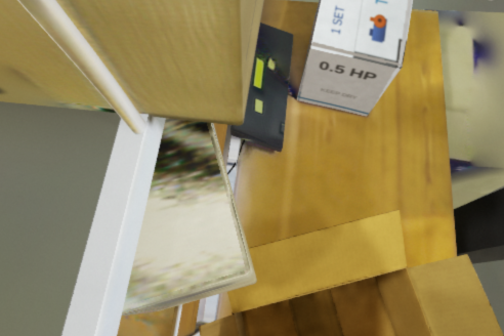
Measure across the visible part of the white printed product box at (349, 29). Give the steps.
Real size ≈ 19.7 cm
Opposite edges: (313, 22), (406, 42)
Size in pixels = √((406 − 313)² + (42 − 22)²) = 95 px
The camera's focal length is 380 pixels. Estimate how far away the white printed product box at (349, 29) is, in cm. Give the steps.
Distance = focal length × real size / size in pixels = 380 × 19.7 / 95 = 78.8 cm
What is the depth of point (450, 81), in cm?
120.9
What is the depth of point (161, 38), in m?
0.188
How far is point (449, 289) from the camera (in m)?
0.595
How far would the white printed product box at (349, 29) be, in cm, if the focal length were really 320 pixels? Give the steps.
Distance = focal length × real size / size in pixels = 320 × 19.7 / 95 = 66.4 cm
